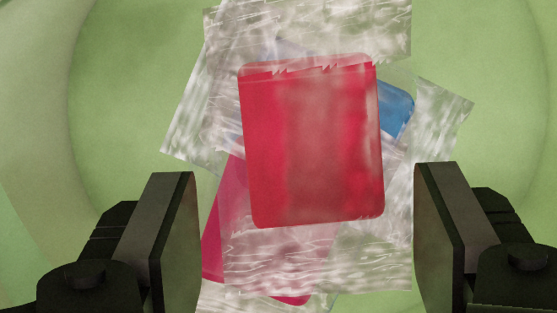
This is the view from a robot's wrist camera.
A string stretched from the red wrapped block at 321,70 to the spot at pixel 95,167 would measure 6.7 centimetres.
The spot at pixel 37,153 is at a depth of 20.0 centimetres.
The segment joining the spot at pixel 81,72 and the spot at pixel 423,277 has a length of 10.6 centimetres.
